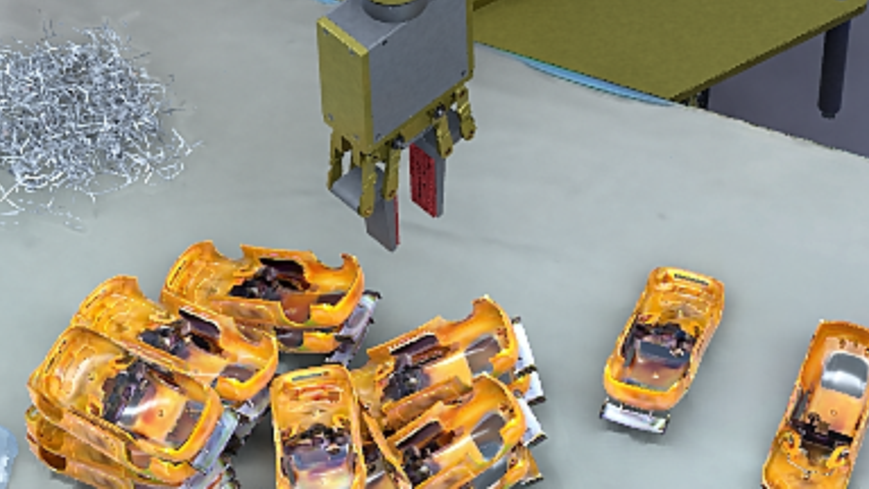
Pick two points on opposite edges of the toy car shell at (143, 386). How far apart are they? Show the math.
Physical size ≈ 5.2 cm
Edges: (119, 436), (157, 360)
Size in pixels = √((157 - 119)² + (436 - 360)²) = 85 px
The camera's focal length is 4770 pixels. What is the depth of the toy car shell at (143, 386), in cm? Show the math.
Depth = focal length · physical size / size in pixels = 4770 · 5.2 / 85 = 291.8 cm
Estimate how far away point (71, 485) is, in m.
2.998
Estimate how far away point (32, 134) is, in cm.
319.1
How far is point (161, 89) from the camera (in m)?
3.227
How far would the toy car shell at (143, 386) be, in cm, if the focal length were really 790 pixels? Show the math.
Depth = focal length · physical size / size in pixels = 790 · 5.2 / 85 = 48.3 cm
